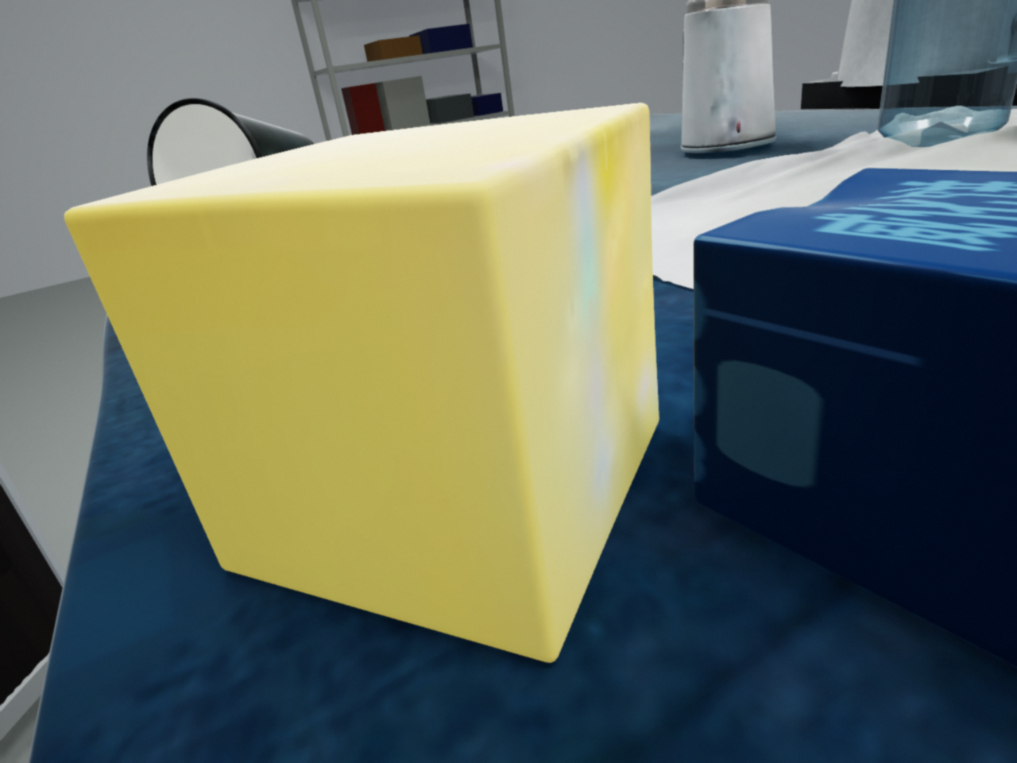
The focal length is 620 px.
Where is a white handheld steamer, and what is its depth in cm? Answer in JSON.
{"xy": [721, 84], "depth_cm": 44.0}
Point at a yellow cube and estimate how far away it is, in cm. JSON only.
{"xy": [410, 446], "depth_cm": 8.3}
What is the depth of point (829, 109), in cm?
63.6
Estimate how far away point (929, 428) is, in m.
0.078
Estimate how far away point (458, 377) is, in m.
0.074
